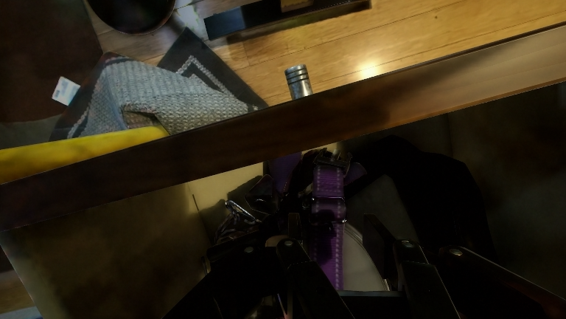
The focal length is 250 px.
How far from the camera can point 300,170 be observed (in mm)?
257

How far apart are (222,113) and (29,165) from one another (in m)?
0.567

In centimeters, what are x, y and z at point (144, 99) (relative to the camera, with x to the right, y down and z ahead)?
(-42.3, -18.3, 75.6)

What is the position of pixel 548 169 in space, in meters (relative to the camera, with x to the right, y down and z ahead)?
(0.167, 0.006, 0.156)

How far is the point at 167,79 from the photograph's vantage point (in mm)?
861

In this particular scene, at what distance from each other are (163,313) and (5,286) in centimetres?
179.5

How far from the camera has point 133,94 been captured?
2.507ft

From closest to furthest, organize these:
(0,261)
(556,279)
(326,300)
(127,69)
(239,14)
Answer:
(326,300) → (556,279) → (239,14) → (127,69) → (0,261)

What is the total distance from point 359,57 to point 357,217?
90.9cm

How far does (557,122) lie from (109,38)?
127.9 centimetres

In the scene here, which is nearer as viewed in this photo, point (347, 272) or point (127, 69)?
point (347, 272)

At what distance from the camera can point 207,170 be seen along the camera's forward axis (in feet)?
0.256

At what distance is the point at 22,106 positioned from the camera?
1047 mm

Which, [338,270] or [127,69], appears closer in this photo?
[338,270]

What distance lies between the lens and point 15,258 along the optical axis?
11.2cm

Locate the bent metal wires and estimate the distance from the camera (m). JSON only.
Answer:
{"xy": [216, 233], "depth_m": 0.265}

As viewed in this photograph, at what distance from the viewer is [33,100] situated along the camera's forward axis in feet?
3.409

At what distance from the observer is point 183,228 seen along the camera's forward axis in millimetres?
240
